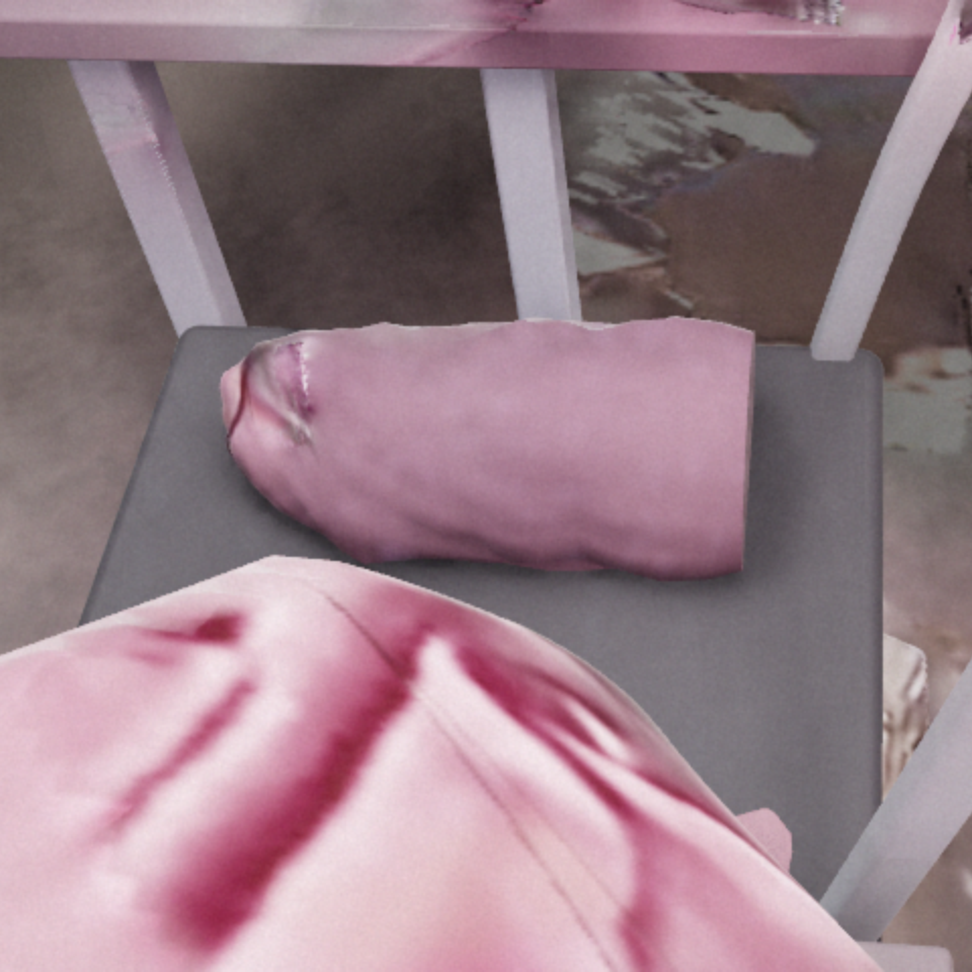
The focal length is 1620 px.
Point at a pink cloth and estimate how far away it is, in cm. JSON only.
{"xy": [383, 448], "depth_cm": 73.7}
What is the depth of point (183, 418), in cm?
83.8
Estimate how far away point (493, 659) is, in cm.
33.6
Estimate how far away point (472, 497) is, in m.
0.732
